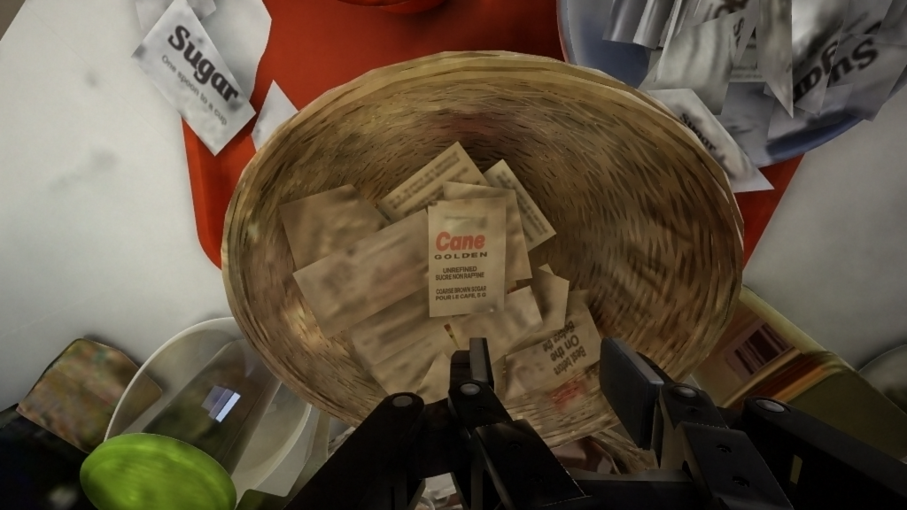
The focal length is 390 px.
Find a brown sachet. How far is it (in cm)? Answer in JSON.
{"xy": [370, 282], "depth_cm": 20.7}
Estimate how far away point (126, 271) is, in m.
0.292
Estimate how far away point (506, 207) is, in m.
0.202
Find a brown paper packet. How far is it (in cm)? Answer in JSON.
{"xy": [464, 282], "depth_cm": 20.7}
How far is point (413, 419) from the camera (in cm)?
9.5
